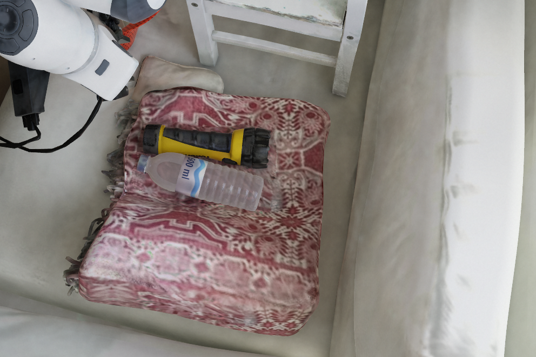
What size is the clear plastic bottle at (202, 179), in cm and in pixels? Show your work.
Real size ≈ 18.4 cm
Opposite edges: (146, 164), (260, 196)
Apparent size = √((260 − 146)² + (196 − 164)²) = 118 px
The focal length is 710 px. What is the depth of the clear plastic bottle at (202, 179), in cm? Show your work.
Distance = focal length × real size ÷ apparent size = 710 × 18.4 ÷ 118 = 110.7 cm
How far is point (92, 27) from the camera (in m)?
0.88
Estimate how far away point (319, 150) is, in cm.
119.6
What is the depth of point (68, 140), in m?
0.95
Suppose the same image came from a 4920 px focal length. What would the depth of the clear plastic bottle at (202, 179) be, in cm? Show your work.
Distance = focal length × real size ÷ apparent size = 4920 × 18.4 ÷ 118 = 767.2 cm
